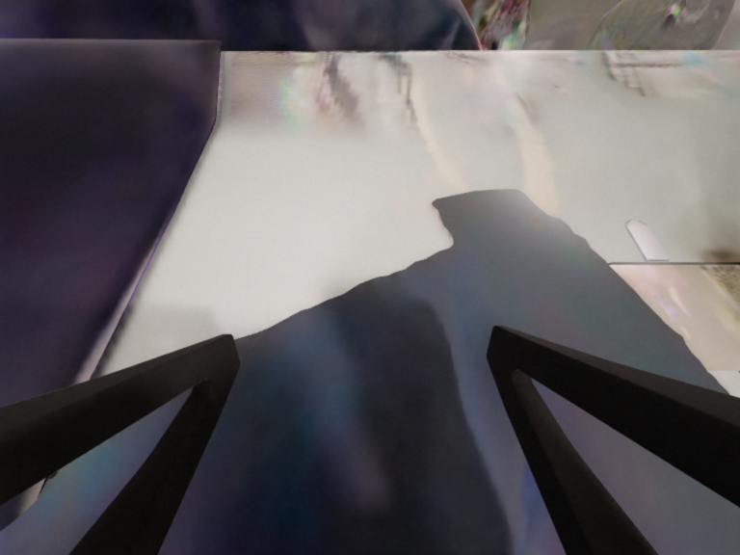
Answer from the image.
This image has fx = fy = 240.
Using the camera on the wrist, should the hand be nudged up or down to point right at pixel column 708, row 84?
(1) down (2) up
(2)
I need to point straight at pixel column 400, row 56. How much left/right, how much up/down?
(1) 3 cm left, then 17 cm up (2) 3 cm right, then 17 cm down (3) 3 cm right, then 17 cm up (4) 3 cm left, then 17 cm down
(3)
how far pixel column 42, row 343 from gripper fingers
(1) 15 cm (2) 7 cm (3) 33 cm (4) 3 cm
(1)
In the direction the fingers point, how far is pixel column 708, row 84 ahead of the jaws?
(1) 21 cm (2) 43 cm
(1)
